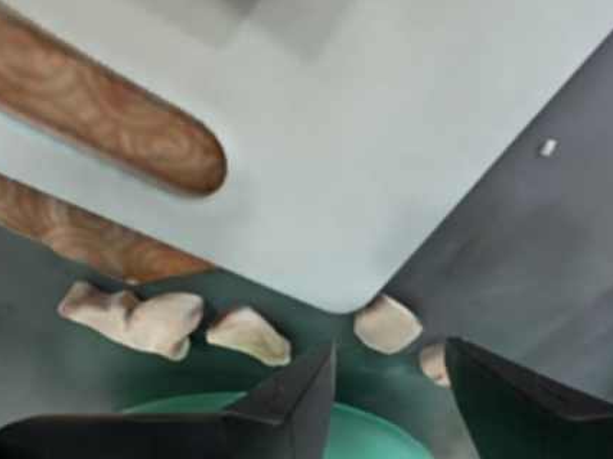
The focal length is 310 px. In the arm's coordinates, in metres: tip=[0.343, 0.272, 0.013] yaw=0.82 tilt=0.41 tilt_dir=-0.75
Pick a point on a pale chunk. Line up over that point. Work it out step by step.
Pale chunk: at (398, 324)
Going straight down, the gripper lands at: (385, 317)
Gap right in the picture ≈ 0.006 m
Gap up in the picture ≈ -0.003 m
Picture right, in the arm's axes = (cos(yaw), sin(yaw)) = (cos(0.82), sin(0.82)) = (0.682, 0.731)
Picture up, in the arm's axes = (-sin(yaw), cos(yaw)) = (-0.731, 0.682)
Move = gap right * picture right + gap up * picture up = 0.006 * (0.682, 0.731) + (-0.003) * (-0.731, 0.682) = (0.006, 0.002) m
New position = tip + move = (0.343, 0.272) + (0.006, 0.002) = (0.349, 0.274) m
Length of the move = sqrt(0.006^2 + 0.002^2) = 0.006 m
Lined up before the move (within 0.02 m)? 0.006 < 0.02, so yes
